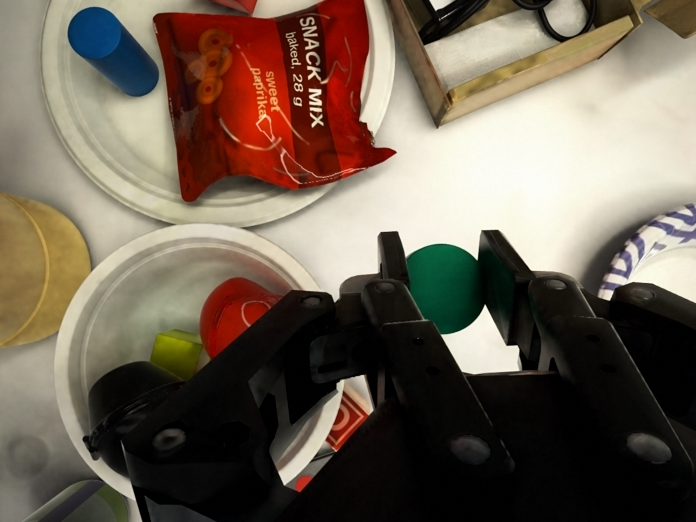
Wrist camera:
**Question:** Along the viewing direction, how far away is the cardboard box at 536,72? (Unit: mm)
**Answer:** 300mm

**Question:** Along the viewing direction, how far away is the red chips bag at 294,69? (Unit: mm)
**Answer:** 290mm

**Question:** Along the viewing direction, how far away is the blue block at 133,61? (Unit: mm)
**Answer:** 295mm

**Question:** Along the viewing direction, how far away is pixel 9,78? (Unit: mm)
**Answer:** 334mm

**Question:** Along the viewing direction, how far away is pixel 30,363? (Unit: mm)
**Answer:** 327mm

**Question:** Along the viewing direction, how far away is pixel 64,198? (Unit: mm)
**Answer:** 331mm

